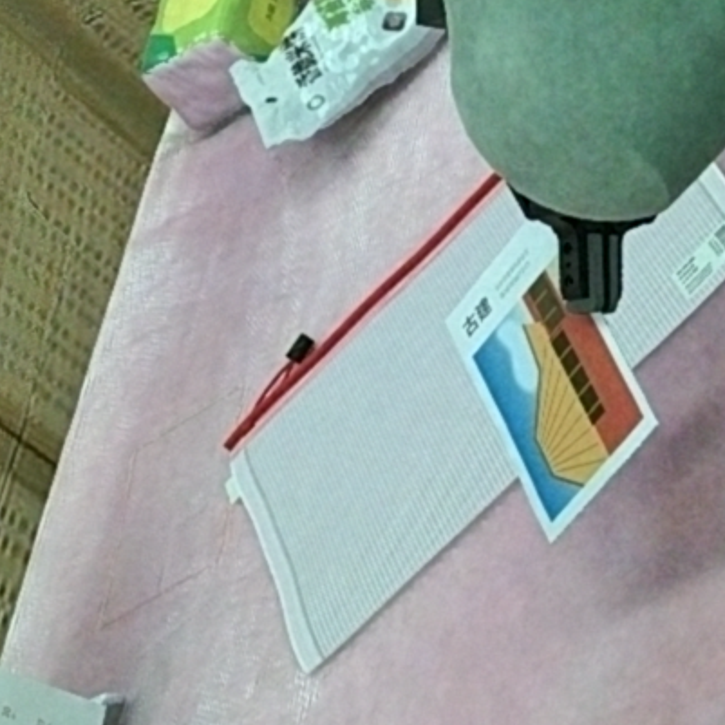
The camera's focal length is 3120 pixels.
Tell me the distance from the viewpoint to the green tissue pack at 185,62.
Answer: 2.15 metres
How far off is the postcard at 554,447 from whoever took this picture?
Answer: 1.53 metres
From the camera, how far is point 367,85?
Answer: 2.01 metres
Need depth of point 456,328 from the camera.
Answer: 1.59 metres
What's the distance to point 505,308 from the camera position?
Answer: 1.56 metres
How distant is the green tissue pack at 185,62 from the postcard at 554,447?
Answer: 0.70 metres
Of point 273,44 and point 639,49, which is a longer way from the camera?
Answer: Point 273,44
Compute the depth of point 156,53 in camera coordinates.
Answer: 2.16 metres
